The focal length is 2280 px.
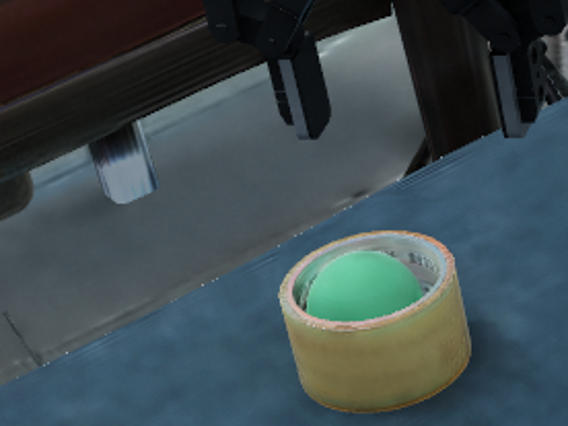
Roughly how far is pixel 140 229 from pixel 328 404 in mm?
1735

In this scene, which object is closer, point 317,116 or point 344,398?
point 317,116

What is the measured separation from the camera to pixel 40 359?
266.2cm

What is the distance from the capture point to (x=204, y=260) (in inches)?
109.22

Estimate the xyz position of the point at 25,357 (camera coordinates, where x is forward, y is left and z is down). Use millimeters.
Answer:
(2672, 302, 169)

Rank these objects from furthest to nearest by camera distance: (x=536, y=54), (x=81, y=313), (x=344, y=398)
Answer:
1. (x=81, y=313)
2. (x=344, y=398)
3. (x=536, y=54)

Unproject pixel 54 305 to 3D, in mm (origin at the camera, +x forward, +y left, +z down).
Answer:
(2758, 277, 112)

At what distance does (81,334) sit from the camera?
8.823ft

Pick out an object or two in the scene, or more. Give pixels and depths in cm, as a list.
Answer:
- yellow tape roll [363,357]: 112.2 cm

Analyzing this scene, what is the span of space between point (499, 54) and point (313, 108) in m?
0.085

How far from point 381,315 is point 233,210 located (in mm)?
1729

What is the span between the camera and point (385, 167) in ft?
9.431

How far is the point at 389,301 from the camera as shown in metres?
1.140

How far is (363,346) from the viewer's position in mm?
1119

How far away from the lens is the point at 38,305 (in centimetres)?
276.6

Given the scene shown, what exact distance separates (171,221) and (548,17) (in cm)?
207.3

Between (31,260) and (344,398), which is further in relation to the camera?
(31,260)

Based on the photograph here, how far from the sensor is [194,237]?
2.826m
